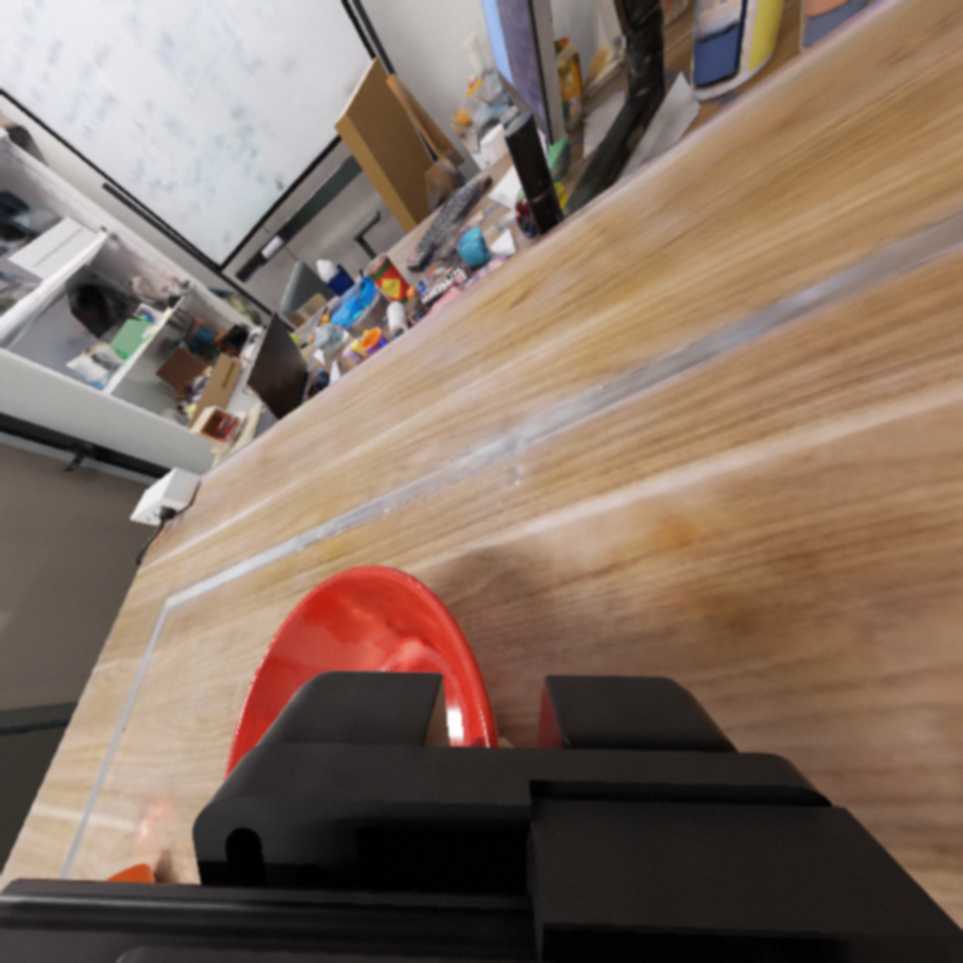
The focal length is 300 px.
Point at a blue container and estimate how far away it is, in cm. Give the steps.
Position in the image: (340, 312)
Opposite edges: (331, 320), (374, 284)
Span in pixels = √((374 − 331)² + (320 − 284)²) = 56 px
Physical span ≈ 14.0 cm
Distance from the camera = focal length × physical span ÷ span in pixels = 300 × 14.0 ÷ 56 = 75.0 cm
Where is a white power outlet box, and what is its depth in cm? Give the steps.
Position in the image: (157, 500)
Opposite edges: (138, 522), (197, 475)
Span in pixels = √((197 − 138)² + (522 − 475)²) = 75 px
Physical span ≈ 15.6 cm
Distance from the camera = focal length × physical span ÷ span in pixels = 300 × 15.6 ÷ 75 = 62.4 cm
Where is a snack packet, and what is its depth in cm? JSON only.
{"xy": [459, 274], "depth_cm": 64.0}
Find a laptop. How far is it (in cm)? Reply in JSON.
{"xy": [283, 372], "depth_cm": 75.8}
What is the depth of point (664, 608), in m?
0.164
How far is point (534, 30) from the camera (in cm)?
32.6
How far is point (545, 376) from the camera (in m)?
0.272
